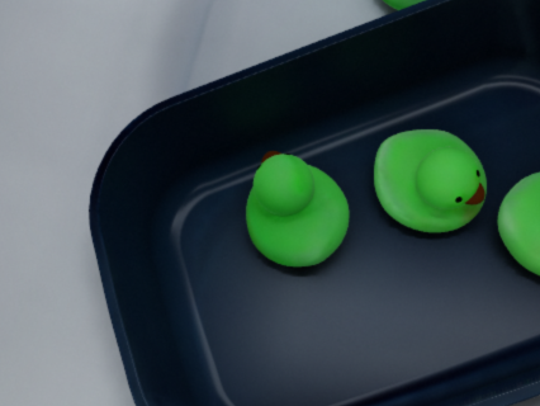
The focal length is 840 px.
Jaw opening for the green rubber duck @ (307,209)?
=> The real-world width of the green rubber duck @ (307,209) is close to 4.9 centimetres.
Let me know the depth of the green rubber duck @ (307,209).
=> In camera coordinates, the green rubber duck @ (307,209) has a depth of 38.5 centimetres.
